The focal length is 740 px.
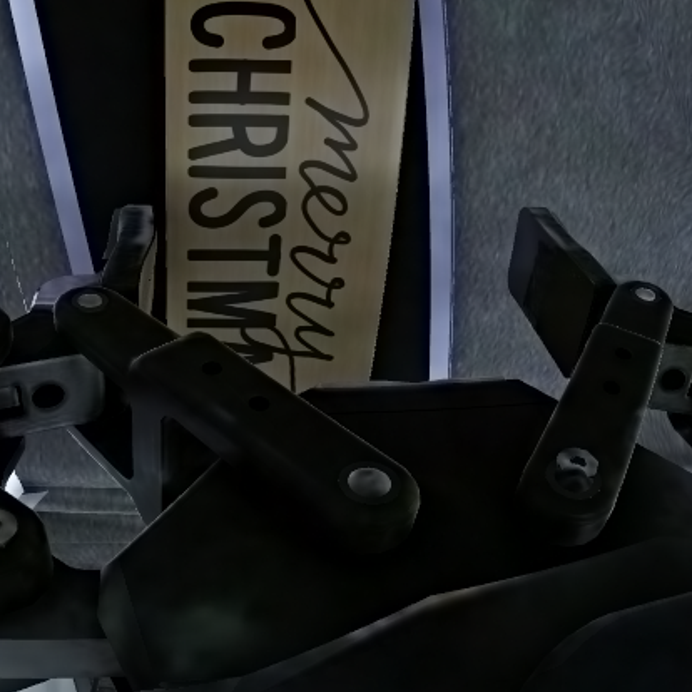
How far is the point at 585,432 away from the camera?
91 mm

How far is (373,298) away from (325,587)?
10.8 cm

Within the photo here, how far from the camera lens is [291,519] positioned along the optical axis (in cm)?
8.3

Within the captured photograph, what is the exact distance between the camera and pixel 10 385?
0.107 metres

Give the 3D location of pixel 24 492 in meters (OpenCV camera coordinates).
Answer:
(-0.099, 0.050, 0.217)

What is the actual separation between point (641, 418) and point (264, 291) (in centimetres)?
9.8

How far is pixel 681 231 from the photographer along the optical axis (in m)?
0.225

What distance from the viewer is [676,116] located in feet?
0.639

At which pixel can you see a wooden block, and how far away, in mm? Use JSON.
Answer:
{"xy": [261, 189], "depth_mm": 156}

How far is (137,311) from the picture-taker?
0.110 metres

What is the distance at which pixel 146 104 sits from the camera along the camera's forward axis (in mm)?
163

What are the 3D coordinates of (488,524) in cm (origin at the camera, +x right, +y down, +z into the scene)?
(1.7, 2.1, 8.5)

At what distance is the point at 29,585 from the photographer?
72 mm
